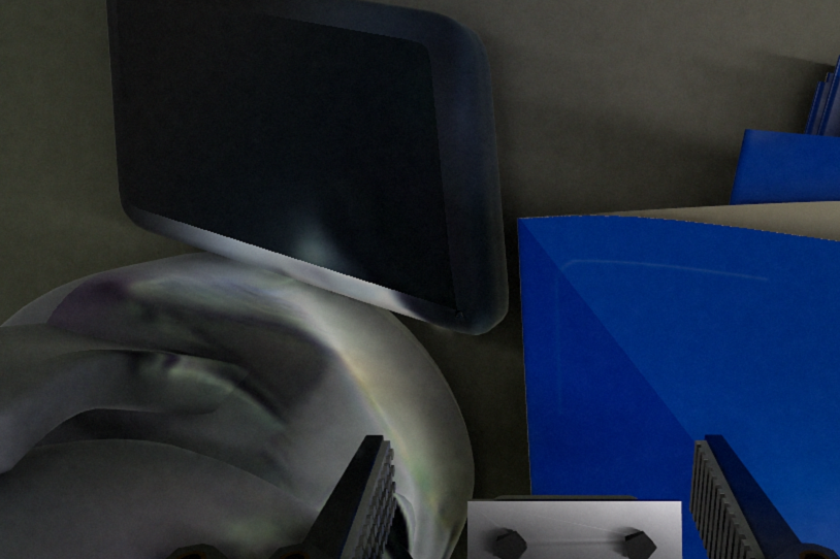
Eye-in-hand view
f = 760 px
The lateral shift required before the jaws line up with the black rounded slab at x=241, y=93 is 11.3 cm to the left.
If you compare pixel x=618, y=184 and pixel x=807, y=111, the one nearest the gripper jaws is pixel x=618, y=184.
The side of the gripper that pixel x=810, y=430 is on is the right.
The approach-axis offset between the TCP and the black rounded slab is 10.7 cm.
